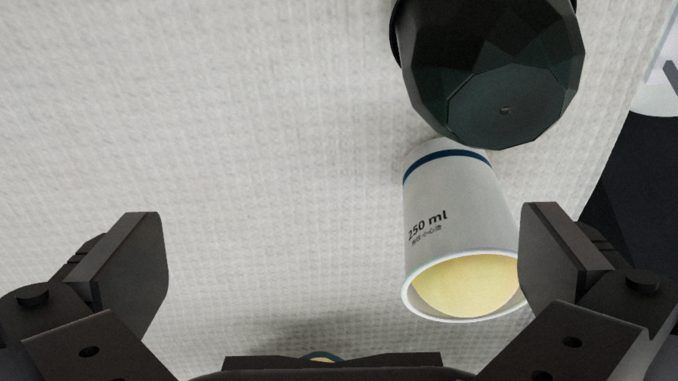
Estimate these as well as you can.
[request] Give me the direct distance from pixel (676, 360) to pixel (59, 355). I need it in centimetres.
[reply] 9.1 cm
[request] Between pixel (676, 360) and pixel (422, 110), which is further from where the shot was taken?
[reply] Pixel (422, 110)
[request] From where the camera stands, is pixel (127, 363) or pixel (450, 264) closer?
[reply] Pixel (127, 363)
[request] how far pixel (267, 360) from pixel (422, 110)
I need it in centimetres.
[reply] 17.8 cm
